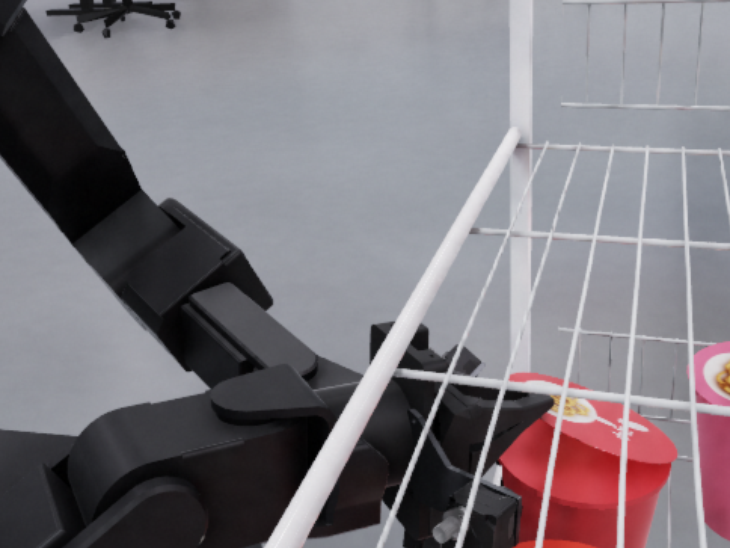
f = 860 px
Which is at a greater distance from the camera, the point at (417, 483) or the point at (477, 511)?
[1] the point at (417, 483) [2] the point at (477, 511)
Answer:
[1] the point at (417, 483)
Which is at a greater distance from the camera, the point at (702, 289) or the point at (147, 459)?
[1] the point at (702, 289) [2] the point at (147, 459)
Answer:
[1] the point at (702, 289)
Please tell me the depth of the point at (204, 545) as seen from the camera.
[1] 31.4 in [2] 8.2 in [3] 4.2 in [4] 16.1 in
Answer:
[4] 16.1 in
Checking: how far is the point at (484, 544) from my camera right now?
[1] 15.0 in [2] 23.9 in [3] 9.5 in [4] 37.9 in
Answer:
[1] 15.0 in
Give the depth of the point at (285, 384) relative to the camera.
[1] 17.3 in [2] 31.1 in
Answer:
[1] 17.3 in
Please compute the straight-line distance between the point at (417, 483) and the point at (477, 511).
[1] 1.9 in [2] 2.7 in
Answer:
[2] 2.7 in
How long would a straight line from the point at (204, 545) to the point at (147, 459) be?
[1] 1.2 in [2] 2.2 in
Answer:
[2] 2.2 in
